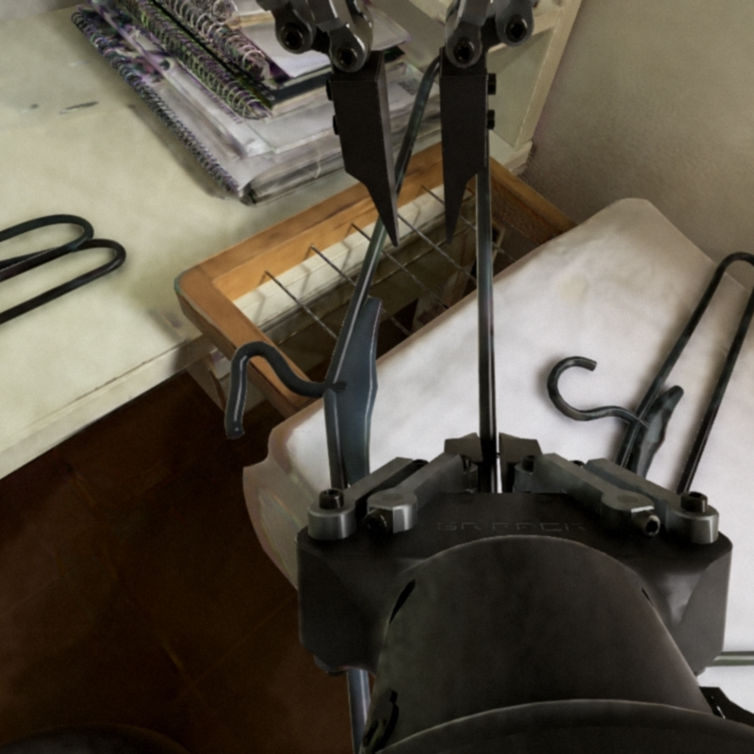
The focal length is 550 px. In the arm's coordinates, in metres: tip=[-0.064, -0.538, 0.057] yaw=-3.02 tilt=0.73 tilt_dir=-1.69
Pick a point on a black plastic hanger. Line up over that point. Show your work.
Black plastic hanger: at (647, 438)
Going straight down, the gripper lands at: (448, 498)
Gap right in the picture ~ 0.123 m
Gap up in the picture ~ 0.044 m
Picture right, in the arm's axes = (cos(yaw), sin(yaw)) = (cos(-3.02), sin(-3.02)) = (-0.993, -0.121)
Picture up, in the arm's axes = (-sin(yaw), cos(yaw)) = (0.121, -0.993)
Move = gap right * picture right + gap up * picture up = 0.123 * (-0.993, -0.121) + 0.044 * (0.121, -0.993) = (-0.117, -0.059) m
Goal = tip + move = (-0.064, -0.538) + (-0.117, -0.059) = (-0.181, -0.597) m
Distance to move = sqrt((-0.117)**2 + (-0.059)**2) = 0.131 m
Lined up to begin with (within 0.02 m)? 0.131 >= 0.02, so no
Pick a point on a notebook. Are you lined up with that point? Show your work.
Notebook: at (242, 90)
Going straight down, the gripper lands at: (448, 498)
Gap right in the picture ~ -0.178 m
Gap up in the picture ~ 0.347 m
Picture right, in the arm's axes = (cos(yaw), sin(yaw)) = (cos(-3.02), sin(-3.02)) = (-0.993, -0.121)
Picture up, in the arm's axes = (-sin(yaw), cos(yaw)) = (0.121, -0.993)
Move = gap right * picture right + gap up * picture up = -0.178 * (-0.993, -0.121) + 0.347 * (0.121, -0.993) = (0.219, -0.323) m
Goal = tip + move = (-0.064, -0.538) + (0.219, -0.323) = (0.155, -0.861) m
Distance to move = sqrt(0.219**2 + (-0.323)**2) = 0.390 m
Lined up (within 0.02 m)? 0.390 >= 0.02, so no
